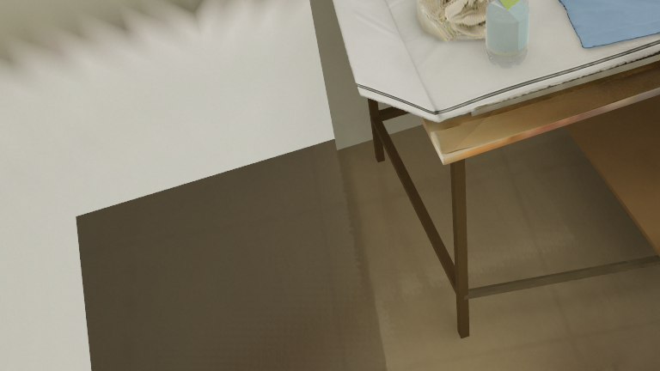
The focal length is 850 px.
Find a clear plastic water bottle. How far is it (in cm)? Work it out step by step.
Pixel: (504, 33)
Opposite edges: (485, 34), (528, 34)
Size in pixels = 528 - 485 = 43 px
True size ~ 8.0 cm
Distance from the camera = focal length * true size / size in pixels = 850 * 8.0 / 43 = 158.1 cm
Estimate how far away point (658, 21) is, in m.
1.686
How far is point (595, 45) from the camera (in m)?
1.664
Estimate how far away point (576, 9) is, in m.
1.746
